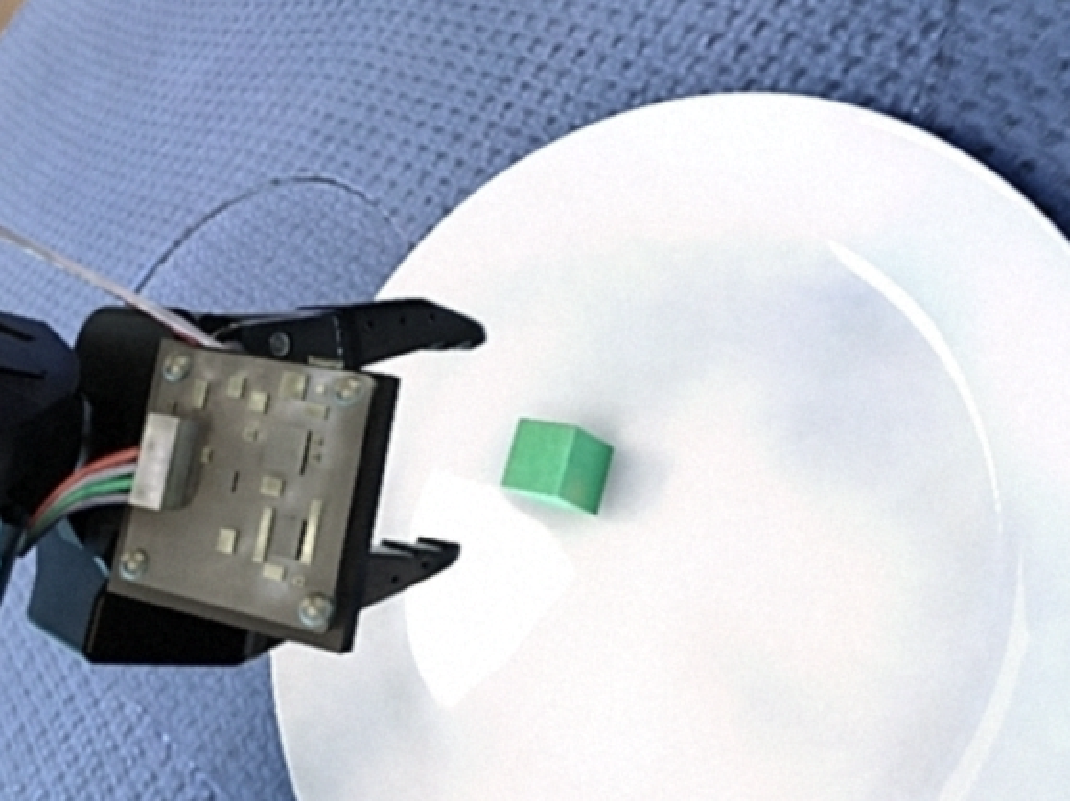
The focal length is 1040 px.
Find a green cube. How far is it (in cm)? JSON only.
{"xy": [534, 468], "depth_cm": 28.3}
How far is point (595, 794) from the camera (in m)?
0.257
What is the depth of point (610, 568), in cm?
27.8
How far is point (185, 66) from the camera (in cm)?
58.1
